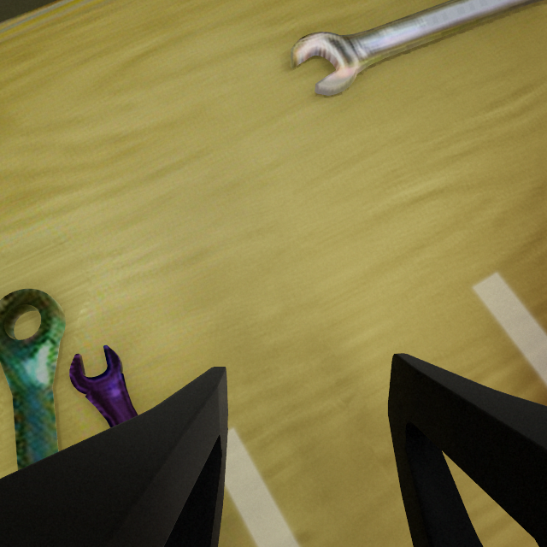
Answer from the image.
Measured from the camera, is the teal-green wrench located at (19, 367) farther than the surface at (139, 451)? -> Yes.
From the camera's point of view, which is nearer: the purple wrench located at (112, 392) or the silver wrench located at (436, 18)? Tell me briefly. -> Should be the purple wrench.
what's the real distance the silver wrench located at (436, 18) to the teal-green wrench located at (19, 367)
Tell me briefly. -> About 21.9 centimeters apart.
